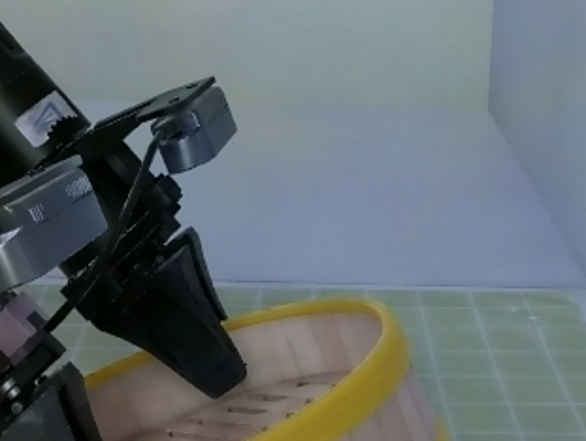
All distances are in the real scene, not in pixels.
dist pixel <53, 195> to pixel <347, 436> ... 159 mm.
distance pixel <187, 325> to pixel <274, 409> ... 63 mm.
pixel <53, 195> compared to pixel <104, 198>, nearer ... Pixel <53, 195>.
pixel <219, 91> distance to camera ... 763 mm.
